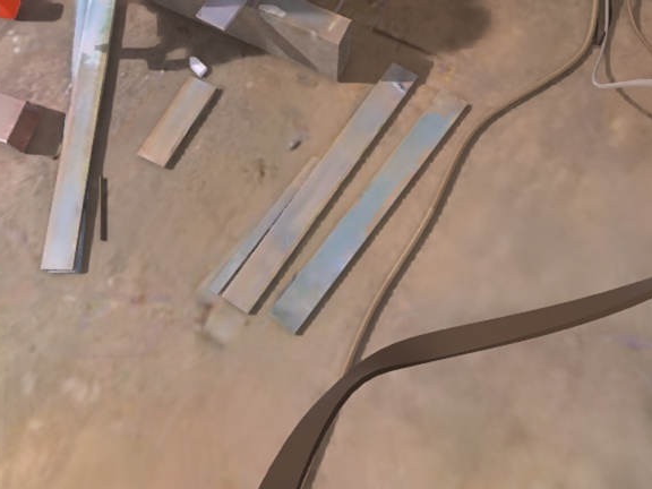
Depth to the tan cord at column 357, row 342, please.
23.6 inches
Which object has the greater depth, the surface at column 588, row 308 or the short flat offcut at column 153, row 146?
The short flat offcut at column 153, row 146
i need the depth for the surface at column 163, row 128
26.3 inches
what depth is the flat bar at column 79, row 153 at
25.8 inches
Along the viewing direction, how far away is the surface at column 362, row 108?
26.7 inches
